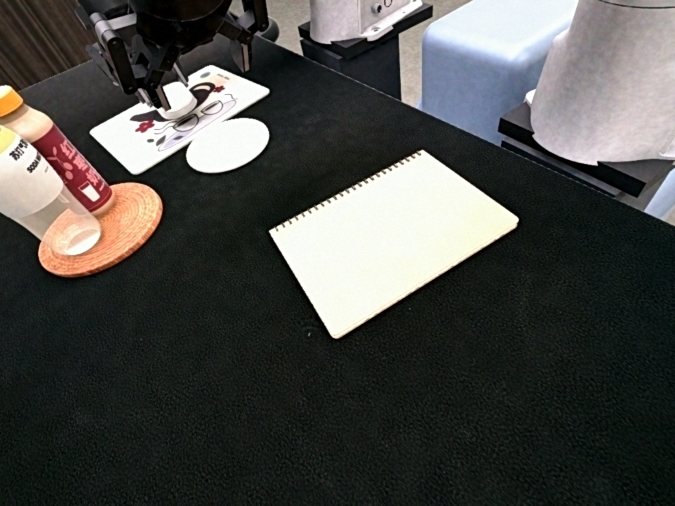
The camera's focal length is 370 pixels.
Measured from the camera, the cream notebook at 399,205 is 404 millimetres away.
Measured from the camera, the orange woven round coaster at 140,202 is 488 millimetres away.
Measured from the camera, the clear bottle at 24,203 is 370 millimetres away.
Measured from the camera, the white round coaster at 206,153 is 538 millimetres away.
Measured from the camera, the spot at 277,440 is 285 millimetres away.
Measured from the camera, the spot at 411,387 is 292 millimetres away.
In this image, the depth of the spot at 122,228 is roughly 461 millimetres.
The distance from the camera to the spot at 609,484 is 234 millimetres.
